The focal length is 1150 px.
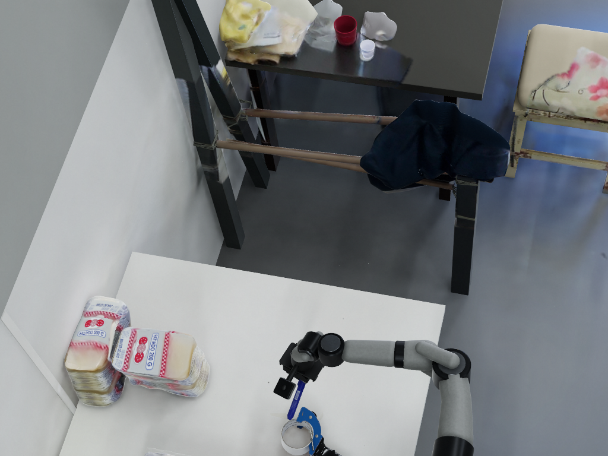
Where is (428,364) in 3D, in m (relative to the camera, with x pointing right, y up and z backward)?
(0.287, -0.313, -2.653)

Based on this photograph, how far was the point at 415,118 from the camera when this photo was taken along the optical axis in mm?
3493

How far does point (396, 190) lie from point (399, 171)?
1.205 ft

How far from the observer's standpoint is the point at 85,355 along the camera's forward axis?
118.35 inches

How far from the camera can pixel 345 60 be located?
12.385 ft

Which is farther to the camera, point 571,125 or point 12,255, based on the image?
point 571,125

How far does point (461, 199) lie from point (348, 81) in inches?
21.61

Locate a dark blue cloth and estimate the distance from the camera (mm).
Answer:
(467, 147), 3454 mm

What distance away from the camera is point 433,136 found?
3.499 metres

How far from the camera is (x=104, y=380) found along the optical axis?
3.055 metres

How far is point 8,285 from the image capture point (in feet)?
8.549

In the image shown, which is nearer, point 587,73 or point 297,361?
point 297,361

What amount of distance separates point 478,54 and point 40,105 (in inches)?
64.97

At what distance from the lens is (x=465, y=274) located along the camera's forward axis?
4.032m

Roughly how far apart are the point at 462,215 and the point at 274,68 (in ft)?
2.578

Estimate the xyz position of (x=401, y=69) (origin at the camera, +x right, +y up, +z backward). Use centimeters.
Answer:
(31.6, 51.5, -373.9)

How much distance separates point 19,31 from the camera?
8.011 feet

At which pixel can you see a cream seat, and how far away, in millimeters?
(567, 94), 3909 millimeters
